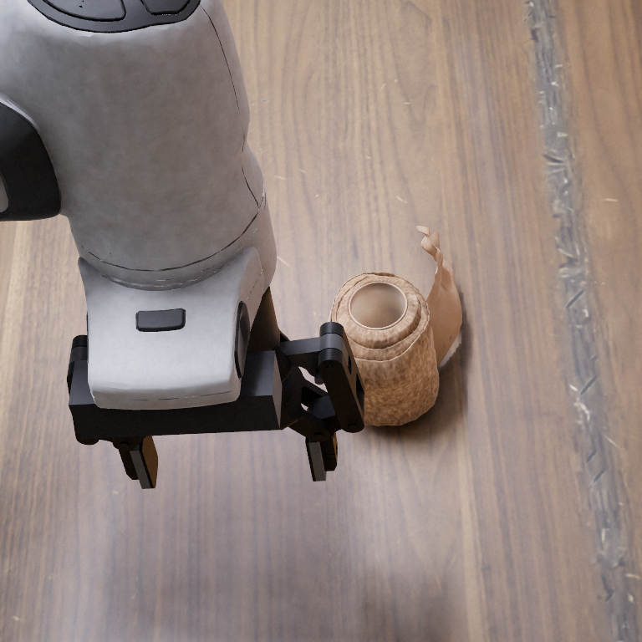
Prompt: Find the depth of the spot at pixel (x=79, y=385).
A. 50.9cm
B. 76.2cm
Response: B

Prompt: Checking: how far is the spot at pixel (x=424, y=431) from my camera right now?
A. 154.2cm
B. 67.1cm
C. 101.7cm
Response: C

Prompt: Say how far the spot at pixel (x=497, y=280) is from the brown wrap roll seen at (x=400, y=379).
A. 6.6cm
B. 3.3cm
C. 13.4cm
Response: C

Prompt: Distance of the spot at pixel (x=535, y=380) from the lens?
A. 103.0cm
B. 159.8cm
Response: A

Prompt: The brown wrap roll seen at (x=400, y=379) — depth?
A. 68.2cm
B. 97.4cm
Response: B

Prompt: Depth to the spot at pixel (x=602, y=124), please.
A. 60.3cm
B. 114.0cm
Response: B

